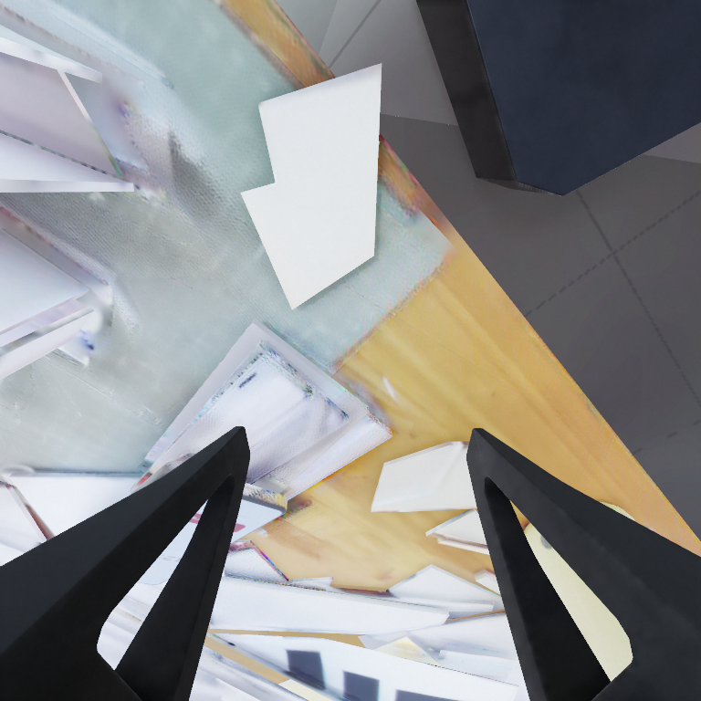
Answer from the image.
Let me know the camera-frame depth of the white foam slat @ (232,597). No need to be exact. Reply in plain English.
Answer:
Approximately 0.27 meters.
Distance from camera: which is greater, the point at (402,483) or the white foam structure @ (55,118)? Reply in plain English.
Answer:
the point at (402,483)
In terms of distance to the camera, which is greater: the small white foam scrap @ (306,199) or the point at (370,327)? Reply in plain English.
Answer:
The more distant is the point at (370,327).
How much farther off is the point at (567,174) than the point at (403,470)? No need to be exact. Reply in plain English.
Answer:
The point at (567,174) is 0.33 meters farther back.
